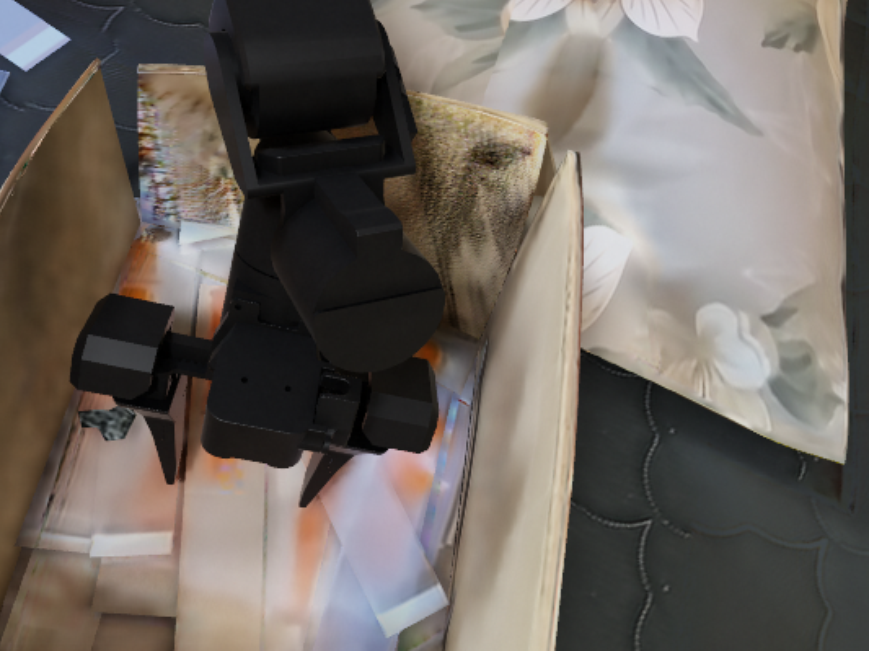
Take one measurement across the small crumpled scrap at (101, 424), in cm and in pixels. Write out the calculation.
Physical span ≈ 2.9 cm
Edge pixels: (82, 427), (133, 421)
Span in pixels = √((133 - 82)² + (427 - 421)²) = 51 px
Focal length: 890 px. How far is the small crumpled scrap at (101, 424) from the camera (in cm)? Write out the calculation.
Depth = focal length × physical span / span in pixels = 890 × 2.9 / 51 = 50.6 cm
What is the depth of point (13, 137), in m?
0.624
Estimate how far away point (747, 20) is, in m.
0.637
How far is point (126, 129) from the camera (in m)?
0.651
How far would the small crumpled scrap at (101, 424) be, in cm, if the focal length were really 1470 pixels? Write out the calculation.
Depth = focal length × physical span / span in pixels = 1470 × 2.9 / 51 = 83.6 cm
